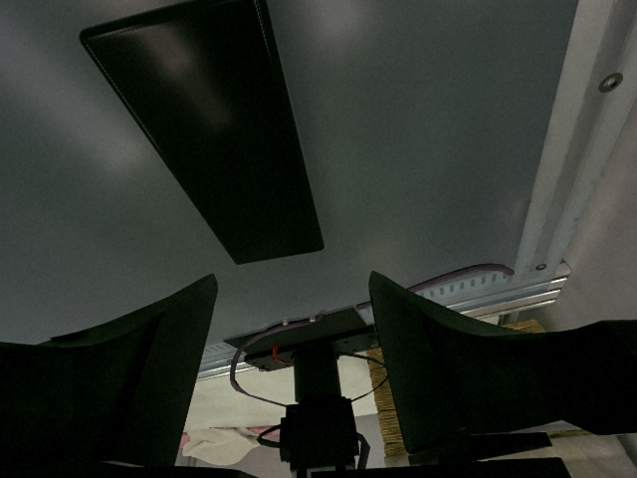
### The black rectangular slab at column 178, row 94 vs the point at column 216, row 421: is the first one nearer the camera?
yes

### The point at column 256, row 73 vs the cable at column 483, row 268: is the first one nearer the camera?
yes

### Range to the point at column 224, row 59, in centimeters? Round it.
The depth of the point at column 224, row 59 is 11 cm.

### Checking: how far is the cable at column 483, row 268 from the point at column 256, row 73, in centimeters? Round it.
The distance separating the cable at column 483, row 268 and the point at column 256, row 73 is roughly 25 cm.

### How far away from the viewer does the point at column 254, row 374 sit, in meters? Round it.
The point at column 254, row 374 has a depth from the camera of 0.51 m.

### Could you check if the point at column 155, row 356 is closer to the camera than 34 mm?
no

